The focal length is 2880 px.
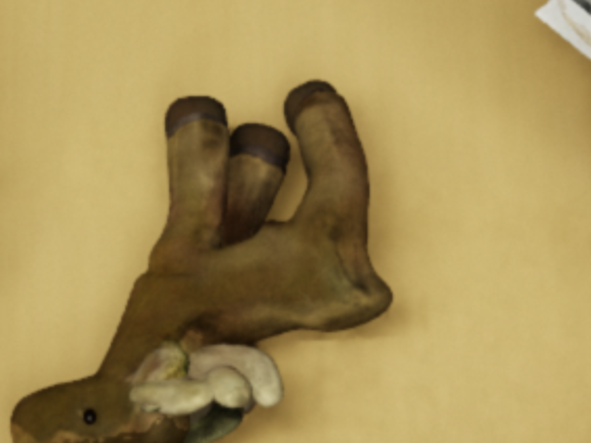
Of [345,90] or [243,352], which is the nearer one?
[243,352]

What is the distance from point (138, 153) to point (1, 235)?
73 millimetres

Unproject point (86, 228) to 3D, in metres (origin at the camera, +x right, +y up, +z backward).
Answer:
(-0.093, -0.003, -1.288)

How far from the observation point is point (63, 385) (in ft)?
3.946

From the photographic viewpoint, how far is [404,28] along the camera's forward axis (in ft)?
4.392

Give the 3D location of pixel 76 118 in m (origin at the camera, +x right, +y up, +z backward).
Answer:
(-0.100, 0.047, -1.315)

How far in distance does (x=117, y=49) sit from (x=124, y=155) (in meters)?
0.057

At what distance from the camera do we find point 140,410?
1187 mm

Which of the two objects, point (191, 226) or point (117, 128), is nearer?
point (191, 226)

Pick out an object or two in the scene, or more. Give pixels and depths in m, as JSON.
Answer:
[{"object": "brown plush animal", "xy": [155, 381], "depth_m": 1.187}]

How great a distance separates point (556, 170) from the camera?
1.302 meters

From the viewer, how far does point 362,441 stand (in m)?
1.238

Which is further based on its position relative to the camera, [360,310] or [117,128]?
[117,128]

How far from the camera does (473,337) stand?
1.262 m

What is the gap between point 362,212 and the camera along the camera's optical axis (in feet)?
4.041

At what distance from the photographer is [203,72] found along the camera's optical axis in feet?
4.354

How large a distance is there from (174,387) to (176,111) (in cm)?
13.6

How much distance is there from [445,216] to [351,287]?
8.7 cm
